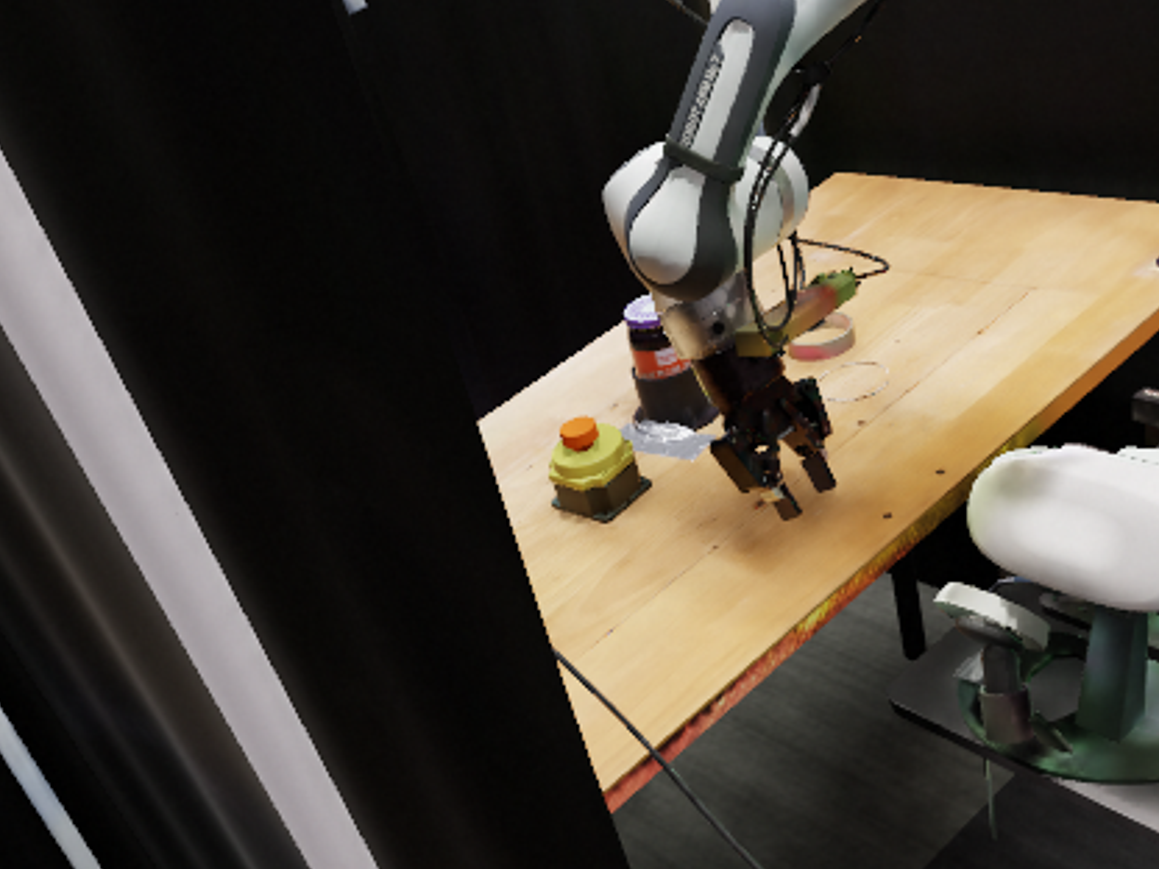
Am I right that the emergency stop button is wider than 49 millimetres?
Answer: yep
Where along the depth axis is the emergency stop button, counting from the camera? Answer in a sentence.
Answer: The distance between the lens and the emergency stop button is 1370 millimetres.
